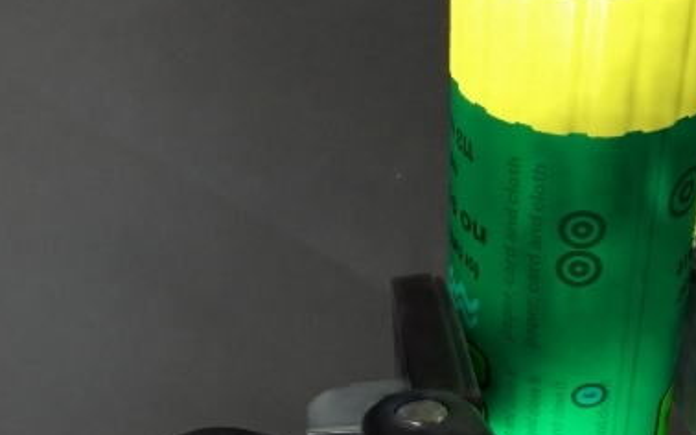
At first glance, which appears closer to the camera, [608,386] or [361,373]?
[608,386]

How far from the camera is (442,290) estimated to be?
0.528 feet

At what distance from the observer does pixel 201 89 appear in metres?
0.351

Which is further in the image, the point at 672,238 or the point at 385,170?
the point at 385,170

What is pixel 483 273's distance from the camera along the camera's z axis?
0.149m

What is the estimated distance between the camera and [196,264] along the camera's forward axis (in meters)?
0.322

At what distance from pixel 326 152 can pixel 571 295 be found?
7.87 inches

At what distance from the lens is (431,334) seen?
147 millimetres

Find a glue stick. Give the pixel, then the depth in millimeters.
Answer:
(597, 67), 127 millimeters

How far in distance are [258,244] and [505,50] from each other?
0.656ft

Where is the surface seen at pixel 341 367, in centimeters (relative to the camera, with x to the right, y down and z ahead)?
(-0.2, 3.6, 30.7)

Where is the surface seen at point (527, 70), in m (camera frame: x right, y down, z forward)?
(0.018, -0.015, 0.130)

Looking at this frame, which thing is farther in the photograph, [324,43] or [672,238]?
[324,43]

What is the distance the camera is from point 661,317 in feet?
0.494

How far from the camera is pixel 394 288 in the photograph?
0.532ft

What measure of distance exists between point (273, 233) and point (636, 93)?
8.03 inches

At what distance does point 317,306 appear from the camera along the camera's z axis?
0.315 m

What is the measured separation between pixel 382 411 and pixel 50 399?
7.66 inches
